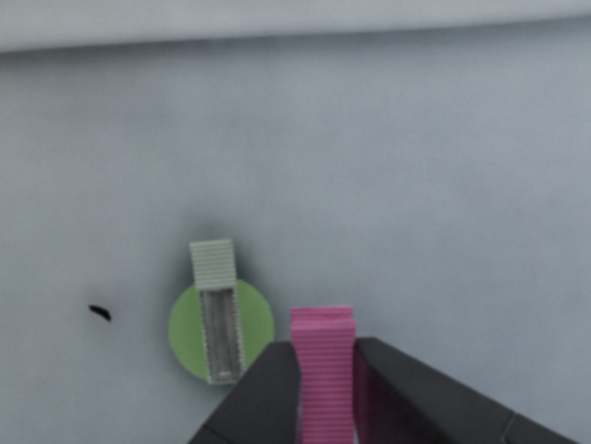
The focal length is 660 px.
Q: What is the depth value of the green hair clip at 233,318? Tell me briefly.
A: Estimated at 15.1 centimeters.
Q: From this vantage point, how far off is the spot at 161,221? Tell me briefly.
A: Roughly 16.1 centimeters.
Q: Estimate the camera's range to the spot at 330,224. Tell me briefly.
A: That's 16.2 centimeters.
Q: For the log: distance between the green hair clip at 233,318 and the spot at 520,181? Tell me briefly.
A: Around 7.6 centimeters.
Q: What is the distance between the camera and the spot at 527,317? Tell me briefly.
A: 16.1 centimeters from the camera.
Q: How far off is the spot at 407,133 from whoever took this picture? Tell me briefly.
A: The spot at 407,133 sits about 16.4 centimeters away.
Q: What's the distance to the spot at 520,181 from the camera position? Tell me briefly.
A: Depth: 16.4 centimeters.
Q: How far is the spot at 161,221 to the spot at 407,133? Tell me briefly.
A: Approximately 6.4 centimeters.
